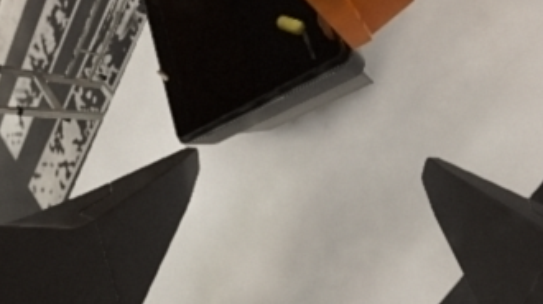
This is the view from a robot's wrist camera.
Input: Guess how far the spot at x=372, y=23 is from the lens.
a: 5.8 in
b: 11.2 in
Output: a
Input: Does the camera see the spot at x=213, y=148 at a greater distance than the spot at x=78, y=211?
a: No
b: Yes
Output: b
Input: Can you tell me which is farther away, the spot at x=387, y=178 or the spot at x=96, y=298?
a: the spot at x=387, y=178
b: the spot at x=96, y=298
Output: a
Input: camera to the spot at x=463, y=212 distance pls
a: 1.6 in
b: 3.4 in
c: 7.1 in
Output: b
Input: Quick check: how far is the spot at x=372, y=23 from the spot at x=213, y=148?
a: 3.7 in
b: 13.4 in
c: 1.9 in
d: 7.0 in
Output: b
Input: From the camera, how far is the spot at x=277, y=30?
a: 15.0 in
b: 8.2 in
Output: a
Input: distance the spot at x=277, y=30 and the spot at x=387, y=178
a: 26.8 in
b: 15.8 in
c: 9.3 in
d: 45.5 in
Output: c
